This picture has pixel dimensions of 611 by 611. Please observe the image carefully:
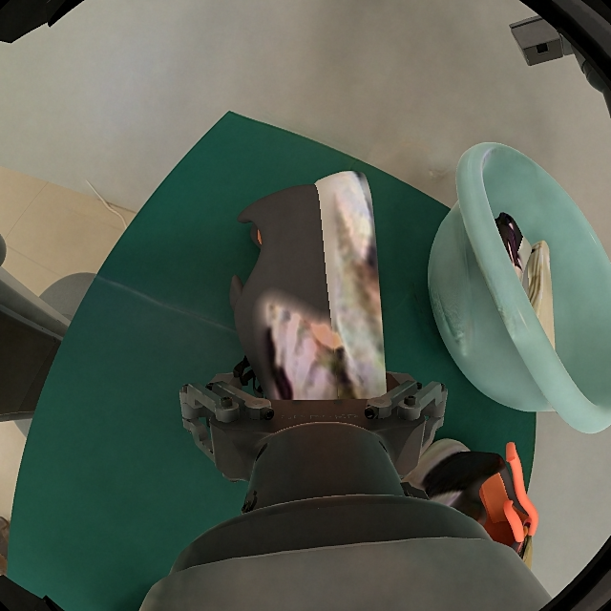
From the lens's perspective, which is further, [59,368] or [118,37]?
[118,37]

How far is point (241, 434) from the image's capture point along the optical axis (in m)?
0.10

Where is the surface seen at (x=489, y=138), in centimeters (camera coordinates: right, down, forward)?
(37.5, -34.0, 44.8)

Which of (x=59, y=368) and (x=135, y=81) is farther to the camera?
(x=135, y=81)

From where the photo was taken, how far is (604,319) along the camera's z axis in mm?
273

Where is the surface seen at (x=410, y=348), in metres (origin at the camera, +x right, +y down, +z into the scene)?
(0.116, 0.048, 0.307)

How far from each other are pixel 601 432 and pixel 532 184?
0.44m

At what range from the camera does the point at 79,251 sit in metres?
0.93

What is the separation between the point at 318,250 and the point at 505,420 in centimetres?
34.3

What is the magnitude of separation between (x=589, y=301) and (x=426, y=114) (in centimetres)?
45.3

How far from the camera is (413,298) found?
0.33 metres

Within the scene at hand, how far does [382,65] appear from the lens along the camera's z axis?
0.40 meters

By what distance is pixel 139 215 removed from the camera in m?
0.28

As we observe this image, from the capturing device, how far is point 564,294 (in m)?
0.35

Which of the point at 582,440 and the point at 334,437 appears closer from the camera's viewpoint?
the point at 334,437

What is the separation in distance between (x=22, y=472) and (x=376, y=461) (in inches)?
12.52

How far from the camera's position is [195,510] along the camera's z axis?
0.19 metres
